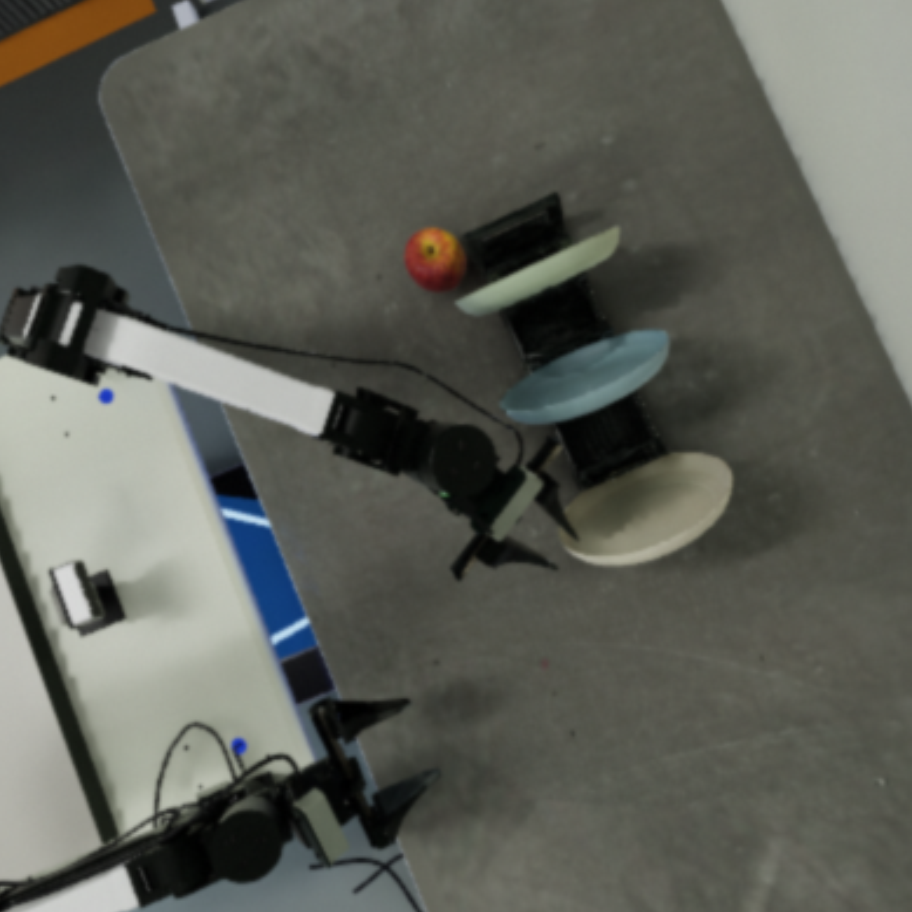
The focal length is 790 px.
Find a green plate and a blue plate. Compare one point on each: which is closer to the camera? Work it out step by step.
Green plate: pixel (552, 275), depth: about 78.0 cm
Blue plate: pixel (641, 350), depth: about 90.2 cm
Comparison: 78.0 < 90.2
Closer: green plate
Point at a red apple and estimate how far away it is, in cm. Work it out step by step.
Position in the image: (430, 270)
Opposite edges: (411, 236), (459, 284)
Size in pixels = sqrt((459 - 411)^2 + (284 - 236)^2) = 68 px
Actual size: about 7.6 cm
Distance = focal length * actual size / size in pixels = 790 * 7.6 / 68 = 88.3 cm
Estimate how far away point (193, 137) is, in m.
1.008
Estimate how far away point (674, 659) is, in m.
0.938
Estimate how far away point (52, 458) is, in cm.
99.4
